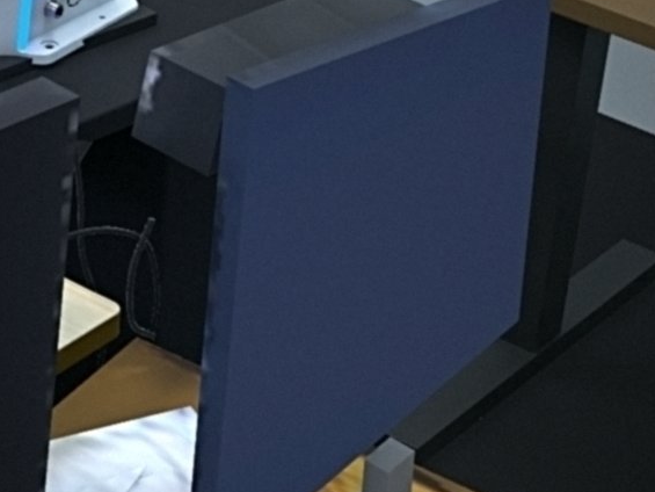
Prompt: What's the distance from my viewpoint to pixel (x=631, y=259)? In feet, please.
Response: Around 10.8 ft

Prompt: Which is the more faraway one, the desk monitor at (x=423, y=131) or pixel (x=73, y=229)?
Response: Pixel (x=73, y=229)

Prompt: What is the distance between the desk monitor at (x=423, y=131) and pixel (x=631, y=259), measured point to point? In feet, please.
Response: Around 6.5 ft

